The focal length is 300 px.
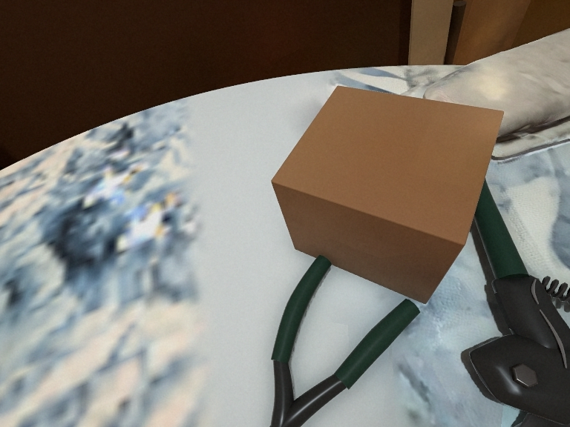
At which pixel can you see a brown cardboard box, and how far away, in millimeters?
(426, 163), 142 millimeters

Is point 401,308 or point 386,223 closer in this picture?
point 386,223

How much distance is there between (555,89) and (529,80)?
18 mm

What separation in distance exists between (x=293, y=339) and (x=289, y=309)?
0.017 metres

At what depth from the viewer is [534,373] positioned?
13.2 centimetres

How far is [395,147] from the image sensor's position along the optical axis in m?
0.150

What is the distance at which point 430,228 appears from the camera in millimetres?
123

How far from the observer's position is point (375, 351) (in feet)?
0.530

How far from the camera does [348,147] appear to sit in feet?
0.515

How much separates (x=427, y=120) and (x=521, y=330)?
11.6cm

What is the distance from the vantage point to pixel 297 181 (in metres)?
0.150

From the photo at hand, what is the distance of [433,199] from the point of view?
130 millimetres

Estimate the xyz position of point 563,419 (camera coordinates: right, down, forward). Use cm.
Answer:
(11.8, 8.8, 12.7)

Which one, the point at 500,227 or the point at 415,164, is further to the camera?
the point at 500,227

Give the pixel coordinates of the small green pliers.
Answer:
(293, 411)

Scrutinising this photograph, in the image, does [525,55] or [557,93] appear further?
[525,55]

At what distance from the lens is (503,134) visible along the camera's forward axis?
0.218m

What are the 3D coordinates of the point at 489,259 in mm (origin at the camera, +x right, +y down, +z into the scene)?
(120, 27, 176)

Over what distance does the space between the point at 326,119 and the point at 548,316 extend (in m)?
0.152
